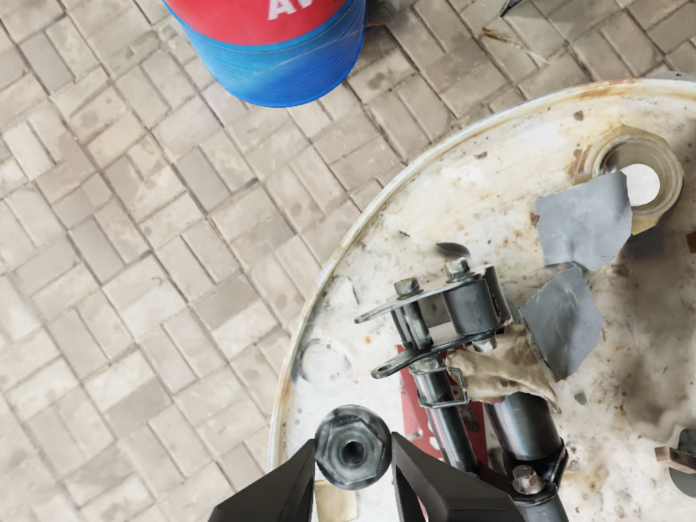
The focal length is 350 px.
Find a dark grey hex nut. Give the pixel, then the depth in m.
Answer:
[367, 452], 0.155 m

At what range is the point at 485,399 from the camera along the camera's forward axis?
23.9 centimetres

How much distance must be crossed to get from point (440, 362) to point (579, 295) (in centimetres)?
14.1

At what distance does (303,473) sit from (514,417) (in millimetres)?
180

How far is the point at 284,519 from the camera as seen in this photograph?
93mm

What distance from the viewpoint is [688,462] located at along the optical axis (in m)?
0.256

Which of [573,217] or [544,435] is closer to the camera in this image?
[544,435]

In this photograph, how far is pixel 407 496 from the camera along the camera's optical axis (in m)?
0.141

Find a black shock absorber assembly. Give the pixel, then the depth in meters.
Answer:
(538, 467), 0.231 meters

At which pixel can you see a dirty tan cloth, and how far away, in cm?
(489, 383), 23.6 cm

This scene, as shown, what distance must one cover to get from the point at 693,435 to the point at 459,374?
0.644 ft

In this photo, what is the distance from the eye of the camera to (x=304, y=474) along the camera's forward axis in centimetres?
12.4

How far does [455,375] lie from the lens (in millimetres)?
239

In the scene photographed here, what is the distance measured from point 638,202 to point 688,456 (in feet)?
0.622

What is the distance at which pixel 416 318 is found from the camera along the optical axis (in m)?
0.227

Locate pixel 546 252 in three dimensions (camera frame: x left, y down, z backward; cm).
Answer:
(-15.9, -0.6, -28.5)

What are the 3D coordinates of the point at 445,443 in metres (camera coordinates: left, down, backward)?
(-0.070, 0.132, -0.253)

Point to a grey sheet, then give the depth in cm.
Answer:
(580, 237), 28.3 cm

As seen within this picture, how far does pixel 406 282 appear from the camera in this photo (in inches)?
8.76

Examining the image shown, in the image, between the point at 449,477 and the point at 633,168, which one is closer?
the point at 449,477

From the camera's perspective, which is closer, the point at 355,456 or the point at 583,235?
the point at 355,456
